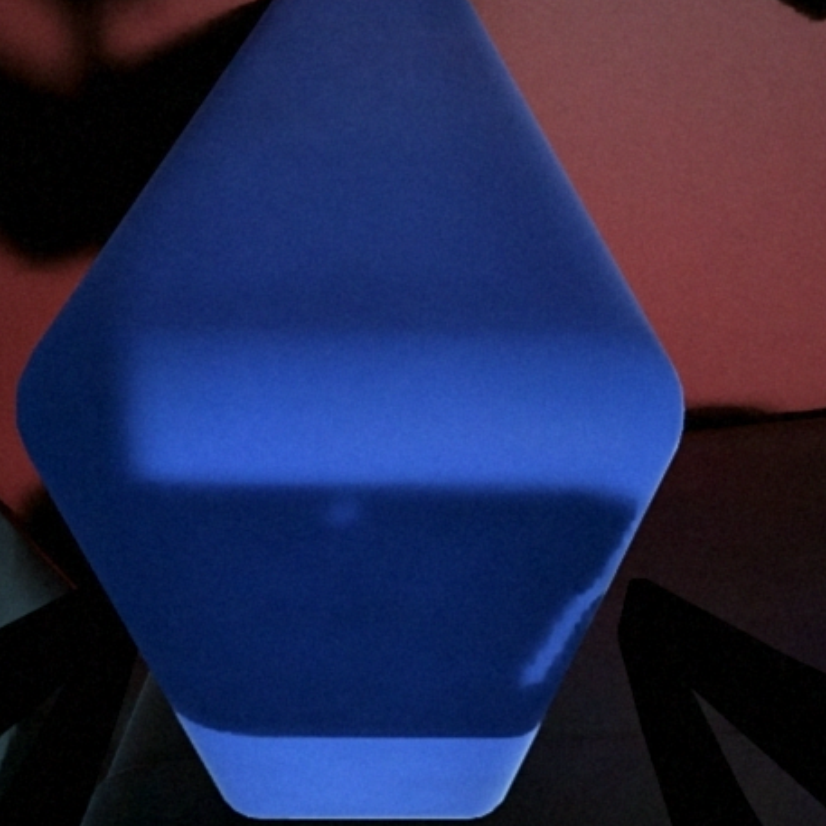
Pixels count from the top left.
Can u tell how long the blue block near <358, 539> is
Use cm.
12.2 cm, roughly.
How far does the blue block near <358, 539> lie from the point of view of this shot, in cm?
I'd estimate 7.0 cm.
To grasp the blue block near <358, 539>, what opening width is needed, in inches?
About 2.9 in across.
